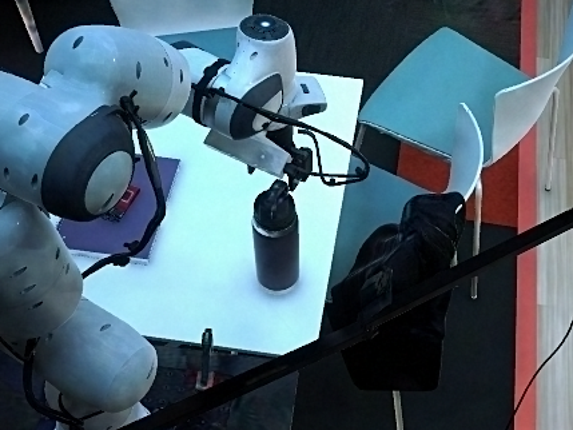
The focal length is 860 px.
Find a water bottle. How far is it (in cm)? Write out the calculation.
Pixel: (270, 250)
Edge pixels: (255, 255), (299, 254)
Apparent span = √((299 − 255)² + (255 − 254)²) = 44 px
Real span ≈ 8.2 cm
Depth = focal length × real span / apparent span = 860 × 8.2 / 44 = 160.3 cm
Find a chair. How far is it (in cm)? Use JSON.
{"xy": [441, 66], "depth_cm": 247.6}
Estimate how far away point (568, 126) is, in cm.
301.7
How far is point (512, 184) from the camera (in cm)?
284.2
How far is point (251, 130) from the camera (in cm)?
118.6
